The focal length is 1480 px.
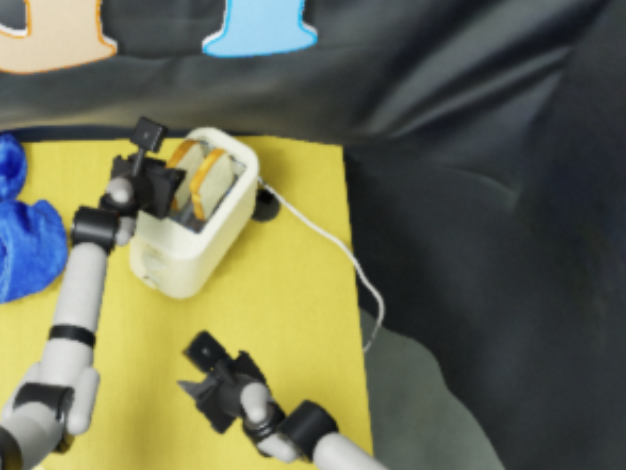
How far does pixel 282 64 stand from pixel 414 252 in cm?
73.5

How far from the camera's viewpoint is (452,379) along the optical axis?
308.2cm

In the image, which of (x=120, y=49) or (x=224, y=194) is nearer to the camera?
(x=120, y=49)

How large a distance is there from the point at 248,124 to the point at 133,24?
1.332ft

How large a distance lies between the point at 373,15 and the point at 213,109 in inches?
14.18

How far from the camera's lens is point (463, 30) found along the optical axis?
2172mm

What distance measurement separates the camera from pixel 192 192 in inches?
87.84

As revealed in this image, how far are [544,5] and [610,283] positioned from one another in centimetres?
55.6

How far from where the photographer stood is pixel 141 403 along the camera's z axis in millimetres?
2273

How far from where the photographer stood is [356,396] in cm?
231.8

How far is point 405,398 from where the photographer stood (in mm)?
3114

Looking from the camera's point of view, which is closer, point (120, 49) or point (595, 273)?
point (120, 49)

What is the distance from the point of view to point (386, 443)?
3.068 meters

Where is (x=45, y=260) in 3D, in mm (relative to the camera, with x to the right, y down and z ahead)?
(-415, 39, 2286)

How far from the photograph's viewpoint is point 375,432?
3.075 metres

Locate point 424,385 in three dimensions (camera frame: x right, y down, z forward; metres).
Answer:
(0.234, 0.317, 3.131)

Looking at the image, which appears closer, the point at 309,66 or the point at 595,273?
the point at 309,66

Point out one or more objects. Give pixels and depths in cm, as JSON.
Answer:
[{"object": "toast slice", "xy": [205, 190], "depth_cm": 223.9}, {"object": "blue towel", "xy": [7, 256], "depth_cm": 227.4}]
